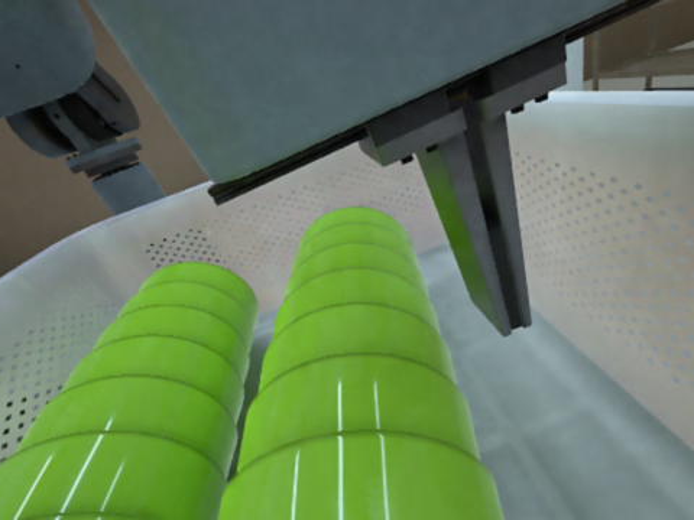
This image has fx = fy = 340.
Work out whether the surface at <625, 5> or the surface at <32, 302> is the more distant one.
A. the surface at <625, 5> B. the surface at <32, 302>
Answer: B.
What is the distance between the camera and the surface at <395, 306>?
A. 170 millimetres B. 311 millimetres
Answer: A.
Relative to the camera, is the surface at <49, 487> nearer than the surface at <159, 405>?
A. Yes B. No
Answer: A.
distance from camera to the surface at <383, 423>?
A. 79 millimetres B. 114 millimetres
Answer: B.
